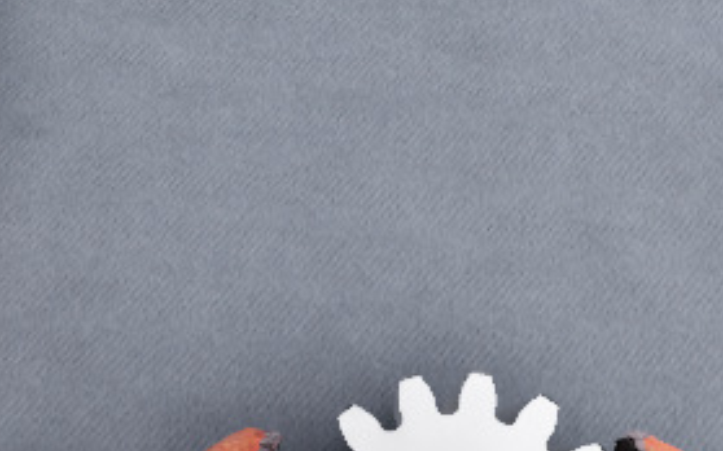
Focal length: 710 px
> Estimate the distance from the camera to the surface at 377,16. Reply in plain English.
From the viewpoint of this photo, the surface at 377,16 is 0.143m away.
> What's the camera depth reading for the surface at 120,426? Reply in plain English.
From where the picture was taken, the surface at 120,426 is about 0.121m away.
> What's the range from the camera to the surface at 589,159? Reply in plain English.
From the viewpoint of this photo, the surface at 589,159 is 0.133m away.
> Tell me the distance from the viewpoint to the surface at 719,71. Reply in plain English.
The surface at 719,71 has a depth from the camera of 0.137m.
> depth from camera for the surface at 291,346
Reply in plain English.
The surface at 291,346 sits 0.124m from the camera.
